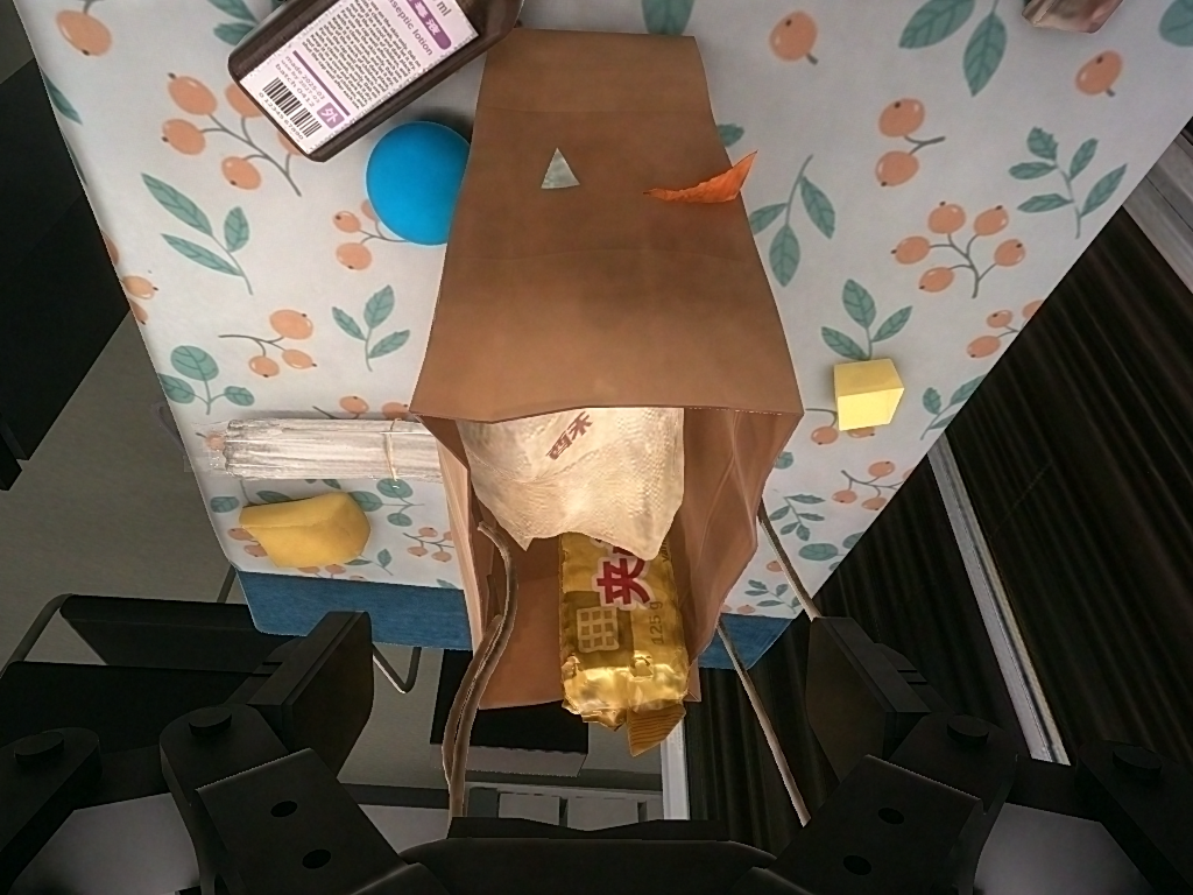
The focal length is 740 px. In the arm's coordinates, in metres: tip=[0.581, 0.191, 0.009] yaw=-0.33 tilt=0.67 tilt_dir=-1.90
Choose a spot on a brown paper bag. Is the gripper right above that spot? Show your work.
Brown paper bag: pixel (622, 318)
Going straight down, the gripper lands at: (595, 325)
Gap right in the picture ≈ 0.008 m
Gap up in the picture ≈ 0.002 m
Picture right, in the arm's axes = (cos(yaw), sin(yaw)) = (cos(-0.33), sin(-0.33)) = (0.946, -0.324)
Picture up, in the arm's axes = (-sin(yaw), cos(yaw)) = (0.324, 0.946)
Move = gap right × picture right + gap up × picture up = 0.008 × (0.946, -0.324) + 0.002 × (0.324, 0.946) = (0.008, -0.001) m
New position = tip + move = (0.581, 0.191) + (0.008, -0.001) = (0.589, 0.190) m
Distance to move = √(0.008² + (-0.001)²) = 0.008 m
Lined up (within 0.02 m)? 0.008 < 0.02, so yes
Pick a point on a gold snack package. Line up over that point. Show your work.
Gold snack package: pixel (642, 667)
Going straight down, the gripper lands at: (595, 325)
Gap right in the picture ≈ 0.022 m
Gap up in the picture ≈ -0.152 m
Picture right, in the arm's axes = (cos(yaw), sin(yaw)) = (cos(-0.33), sin(-0.33)) = (0.946, -0.324)
Picture up, in the arm's axes = (-sin(yaw), cos(yaw)) = (0.324, 0.946)
Move = gap right × picture right + gap up × picture up = 0.022 × (0.946, -0.324) + (-0.152) × (0.324, 0.946) = (-0.028, -0.151) m
New position = tip + move = (0.581, 0.191) + (-0.028, -0.151) = (0.553, 0.040) m
Distance to move = √((-0.028)² + (-0.151)²) = 0.154 m
Lined up before moving (within 0.02 m)? 0.154 ≥ 0.02, so no
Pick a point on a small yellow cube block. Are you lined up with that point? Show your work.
Small yellow cube block: pixel (862, 380)
Going straight down, the gripper lands at: (595, 325)
Gap right in the picture ≈ 0.186 m
Gap up in the picture ≈ -0.214 m
Picture right, in the arm's axes = (cos(yaw), sin(yaw)) = (cos(-0.33), sin(-0.33)) = (0.946, -0.324)
Picture up, in the arm's axes = (-sin(yaw), cos(yaw)) = (0.324, 0.946)
Move = gap right × picture right + gap up × picture up = 0.186 × (0.946, -0.324) + (-0.214) × (0.324, 0.946) = (0.107, -0.263) m
New position = tip + move = (0.581, 0.191) + (0.107, -0.263) = (0.688, -0.072) m
Distance to move = √(0.107² + (-0.263)²) = 0.284 m
Lined up (within 0.02 m)? 0.284 ≥ 0.02, so no
